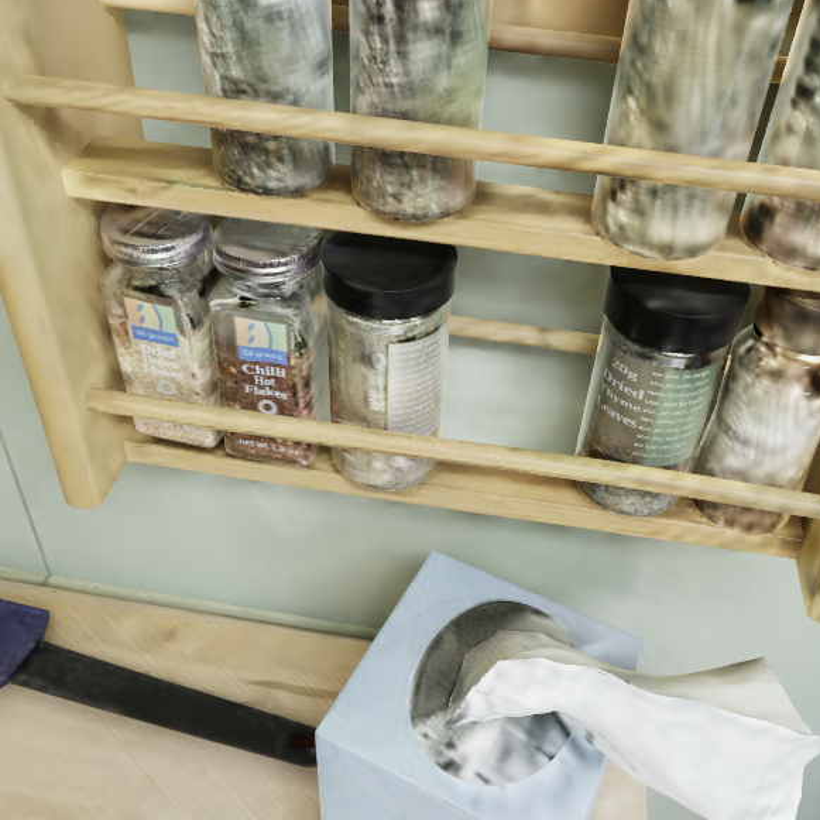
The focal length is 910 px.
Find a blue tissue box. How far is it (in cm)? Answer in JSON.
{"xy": [496, 767], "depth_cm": 36.7}
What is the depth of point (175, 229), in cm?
34.4
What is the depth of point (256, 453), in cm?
39.1
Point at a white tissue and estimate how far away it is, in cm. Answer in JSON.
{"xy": [741, 765], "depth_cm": 31.1}
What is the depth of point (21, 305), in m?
0.320
